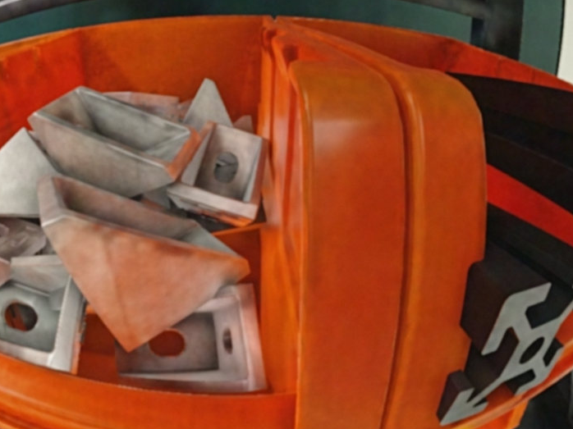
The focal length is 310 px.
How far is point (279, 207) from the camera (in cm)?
6.9
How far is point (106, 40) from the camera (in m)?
0.137
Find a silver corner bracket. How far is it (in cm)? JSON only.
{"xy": [242, 203], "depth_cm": 6.5}
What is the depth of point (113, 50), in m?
0.140
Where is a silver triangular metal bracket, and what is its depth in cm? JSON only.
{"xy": [120, 139], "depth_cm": 7.7}
